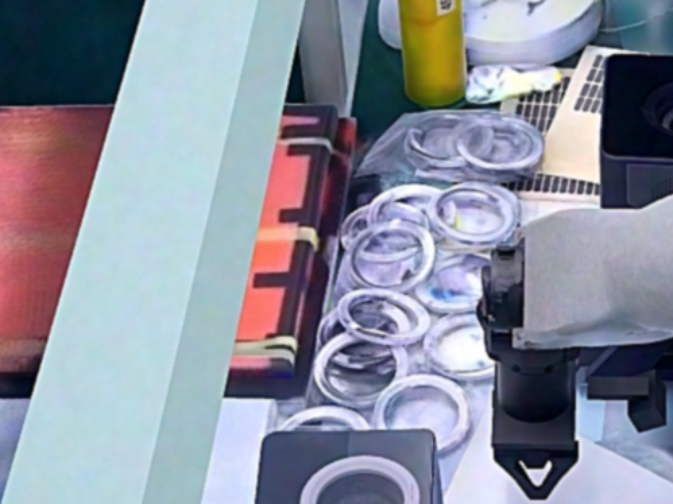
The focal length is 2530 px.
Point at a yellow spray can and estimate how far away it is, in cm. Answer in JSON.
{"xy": [420, 3], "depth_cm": 247.8}
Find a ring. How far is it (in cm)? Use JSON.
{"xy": [399, 289], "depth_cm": 233.1}
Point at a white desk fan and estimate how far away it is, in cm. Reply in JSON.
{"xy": [563, 3], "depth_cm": 260.2}
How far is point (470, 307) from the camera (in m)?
2.298
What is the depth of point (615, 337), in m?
1.824
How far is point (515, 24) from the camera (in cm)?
258.2
